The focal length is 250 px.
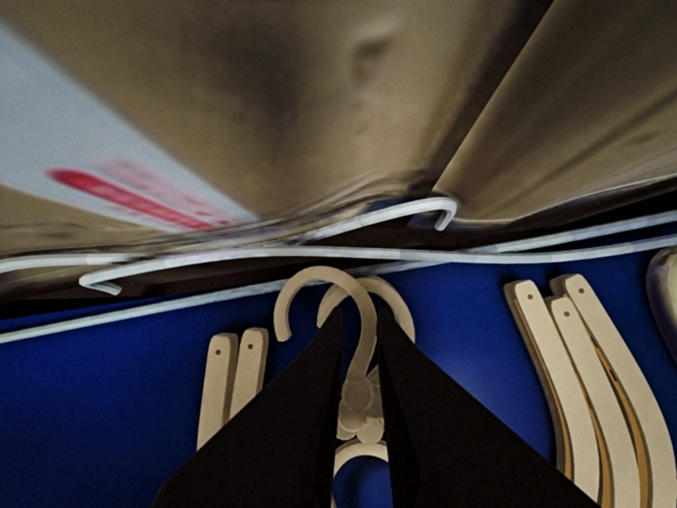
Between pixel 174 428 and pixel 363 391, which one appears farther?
pixel 174 428

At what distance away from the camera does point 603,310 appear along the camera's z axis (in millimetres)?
118

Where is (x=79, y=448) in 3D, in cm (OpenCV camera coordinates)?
(-13.4, 10.0, 13.0)

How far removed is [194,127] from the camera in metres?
0.061

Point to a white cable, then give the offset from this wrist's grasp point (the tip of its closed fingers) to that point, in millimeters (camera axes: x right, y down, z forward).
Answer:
(92, 282), offset (-126, -13, 13)

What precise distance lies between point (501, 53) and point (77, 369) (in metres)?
0.230

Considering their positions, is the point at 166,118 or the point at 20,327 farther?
the point at 20,327

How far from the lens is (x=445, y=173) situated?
0.351 ft

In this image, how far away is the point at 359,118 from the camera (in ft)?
0.278

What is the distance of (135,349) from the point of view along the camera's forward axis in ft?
0.446

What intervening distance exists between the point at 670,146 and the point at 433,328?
103 mm

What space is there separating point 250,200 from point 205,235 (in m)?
0.059

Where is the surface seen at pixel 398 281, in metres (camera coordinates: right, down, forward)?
(0.032, 0.015, 0.134)

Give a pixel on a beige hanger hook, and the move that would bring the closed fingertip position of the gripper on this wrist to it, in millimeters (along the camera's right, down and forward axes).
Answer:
(358,397), offset (-1, 33, -2)

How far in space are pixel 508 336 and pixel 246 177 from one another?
14.3 cm

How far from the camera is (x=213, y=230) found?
0.462 feet

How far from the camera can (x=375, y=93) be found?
0.252ft

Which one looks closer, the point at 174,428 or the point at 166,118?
the point at 166,118

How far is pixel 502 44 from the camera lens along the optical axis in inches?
2.61
